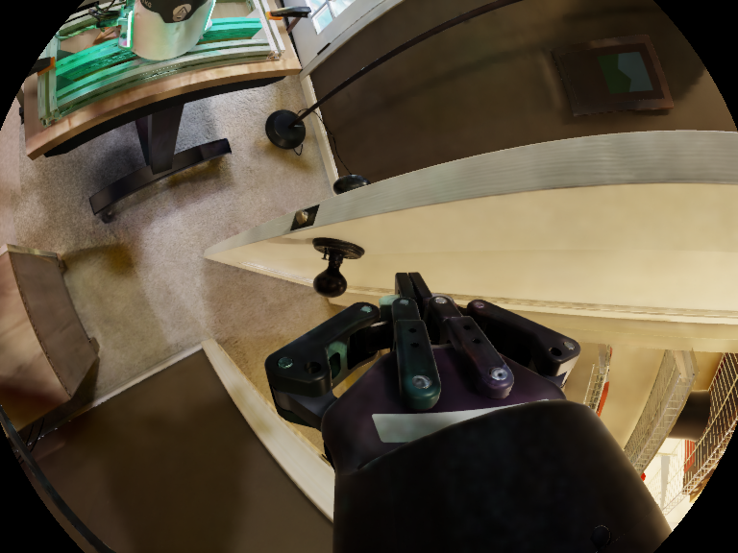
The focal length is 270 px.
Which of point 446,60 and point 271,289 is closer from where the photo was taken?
point 446,60

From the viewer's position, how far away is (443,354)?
0.094m

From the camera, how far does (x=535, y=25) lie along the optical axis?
453mm

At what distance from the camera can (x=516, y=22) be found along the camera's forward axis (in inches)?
19.12

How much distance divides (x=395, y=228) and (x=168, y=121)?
639 mm

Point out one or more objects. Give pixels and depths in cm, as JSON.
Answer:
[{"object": "floor lamp", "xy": [289, 128], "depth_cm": 115.8}]

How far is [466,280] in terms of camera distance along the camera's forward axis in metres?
0.478

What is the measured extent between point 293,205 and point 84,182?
3.241 ft

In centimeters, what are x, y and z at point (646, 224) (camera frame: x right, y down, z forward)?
(17.1, -3.2, 10.4)

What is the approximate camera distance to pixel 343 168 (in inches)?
50.67

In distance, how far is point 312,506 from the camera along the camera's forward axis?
27.3 centimetres

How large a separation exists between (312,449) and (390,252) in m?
0.342

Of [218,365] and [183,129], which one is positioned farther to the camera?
[183,129]

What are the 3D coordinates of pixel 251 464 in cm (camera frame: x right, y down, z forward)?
(-20.2, 32.2, 36.1)

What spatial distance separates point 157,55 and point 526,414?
0.581 m

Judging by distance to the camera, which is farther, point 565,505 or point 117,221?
point 117,221

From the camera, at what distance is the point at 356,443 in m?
0.060

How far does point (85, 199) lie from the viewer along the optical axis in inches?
23.83
